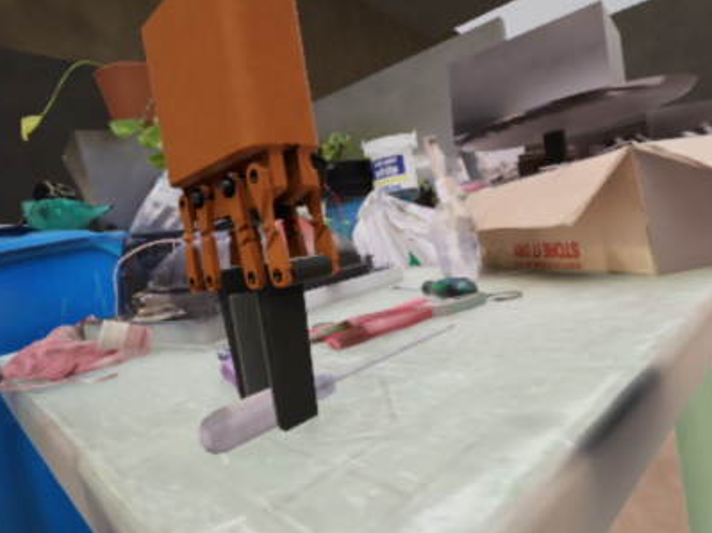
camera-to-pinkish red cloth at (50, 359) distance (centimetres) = 49.0
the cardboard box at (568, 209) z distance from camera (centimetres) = 52.1
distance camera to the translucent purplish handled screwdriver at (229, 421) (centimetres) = 18.8
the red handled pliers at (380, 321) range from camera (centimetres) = 41.3
